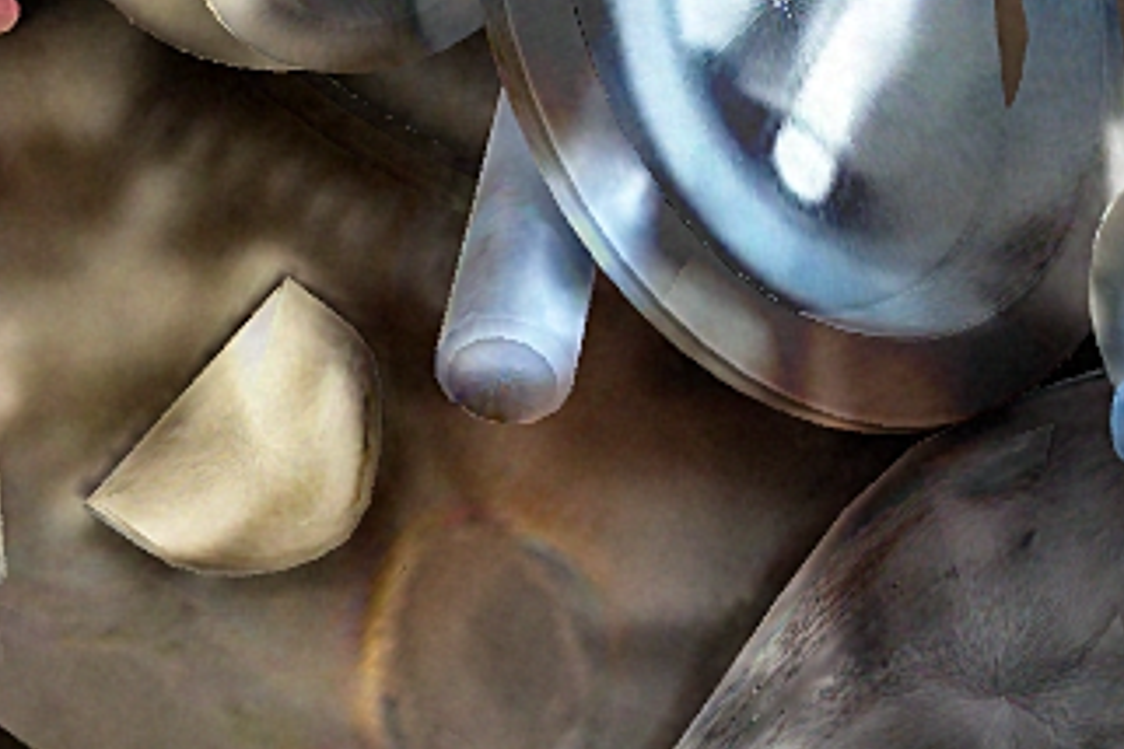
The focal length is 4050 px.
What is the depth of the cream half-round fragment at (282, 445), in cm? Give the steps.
True span ≈ 3.9 cm
Edges: (175, 566), (368, 350)
Span in pixels = sqrt((368 - 175)^2 + (566 - 350)^2) = 290 px
Depth = focal length * true span / span in pixels = 4050 * 3.9 / 290 = 54.5 cm
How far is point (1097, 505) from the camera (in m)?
0.499
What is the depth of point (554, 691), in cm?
50.5
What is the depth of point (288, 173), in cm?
55.0
